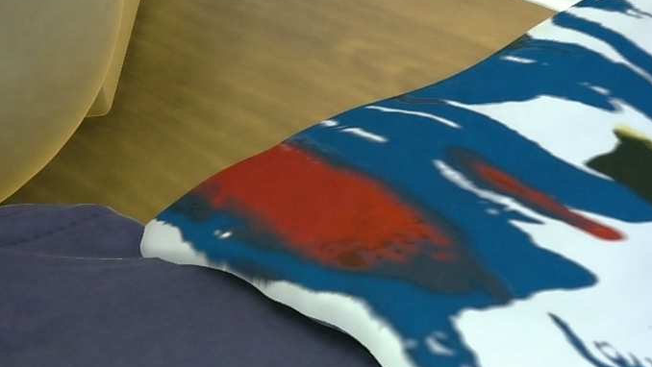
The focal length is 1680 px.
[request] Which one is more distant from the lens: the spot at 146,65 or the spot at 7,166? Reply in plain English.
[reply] Checking the spot at 146,65 against the spot at 7,166, the farther from the camera turns out to be the spot at 146,65.
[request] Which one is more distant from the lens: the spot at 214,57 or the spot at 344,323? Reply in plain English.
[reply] Checking the spot at 214,57 against the spot at 344,323, the farther from the camera turns out to be the spot at 214,57.
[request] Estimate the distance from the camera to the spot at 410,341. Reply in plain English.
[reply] By my estimate, the spot at 410,341 is 260mm from the camera.
